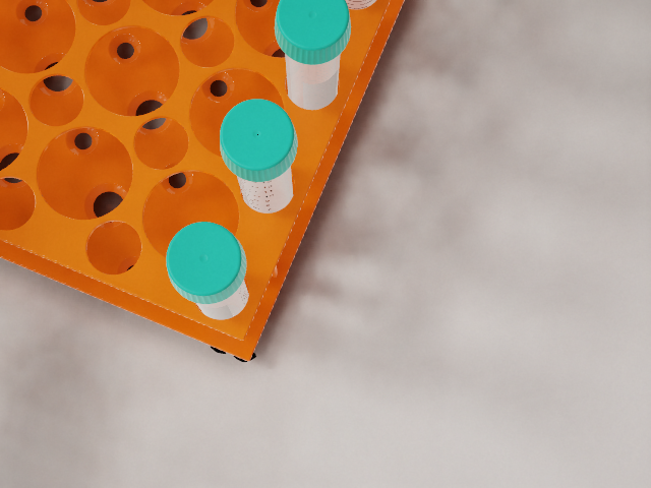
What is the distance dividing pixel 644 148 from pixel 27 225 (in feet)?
0.716

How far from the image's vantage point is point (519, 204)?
0.476 metres

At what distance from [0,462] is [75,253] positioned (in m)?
0.090

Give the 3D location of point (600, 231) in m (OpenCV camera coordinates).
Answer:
(0.097, -0.004, 0.474)

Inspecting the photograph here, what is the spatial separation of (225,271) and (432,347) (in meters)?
0.136

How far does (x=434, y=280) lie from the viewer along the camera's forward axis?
47.0cm

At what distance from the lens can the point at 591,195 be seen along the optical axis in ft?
1.563

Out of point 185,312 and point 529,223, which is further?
point 529,223

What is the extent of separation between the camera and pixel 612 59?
1.594 ft

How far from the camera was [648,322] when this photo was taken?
0.468 meters

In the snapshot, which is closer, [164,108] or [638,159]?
[164,108]

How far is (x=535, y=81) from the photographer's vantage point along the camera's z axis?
48.4 centimetres

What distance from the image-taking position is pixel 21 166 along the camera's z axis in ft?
1.375

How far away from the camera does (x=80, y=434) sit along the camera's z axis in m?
0.459

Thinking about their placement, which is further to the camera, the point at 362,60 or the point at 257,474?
the point at 257,474

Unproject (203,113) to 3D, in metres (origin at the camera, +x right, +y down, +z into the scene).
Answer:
(-0.043, -0.046, 0.472)

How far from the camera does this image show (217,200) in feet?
1.528

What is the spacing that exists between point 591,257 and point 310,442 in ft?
0.388

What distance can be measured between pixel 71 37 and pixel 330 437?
0.169 meters

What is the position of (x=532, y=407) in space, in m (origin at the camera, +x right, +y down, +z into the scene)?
(0.071, 0.056, 0.462)

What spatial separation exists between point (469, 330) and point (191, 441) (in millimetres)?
103
